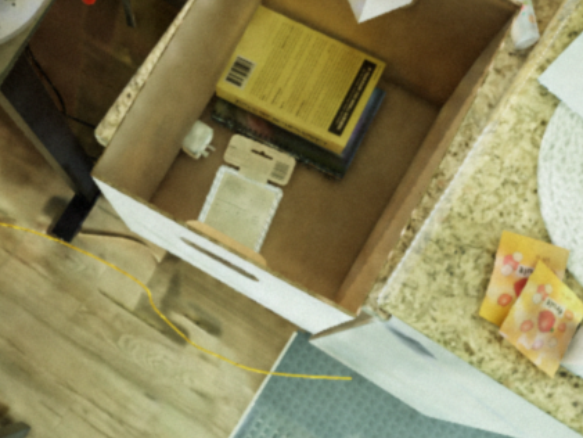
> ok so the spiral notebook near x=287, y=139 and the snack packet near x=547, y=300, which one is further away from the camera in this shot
The farther one is the spiral notebook.
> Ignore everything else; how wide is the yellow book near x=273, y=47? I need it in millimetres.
About 200 mm across.
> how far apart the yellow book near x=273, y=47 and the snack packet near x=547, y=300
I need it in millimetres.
Around 498 mm, point to point.
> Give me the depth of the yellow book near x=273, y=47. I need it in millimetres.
It's roughly 878 mm from the lens.
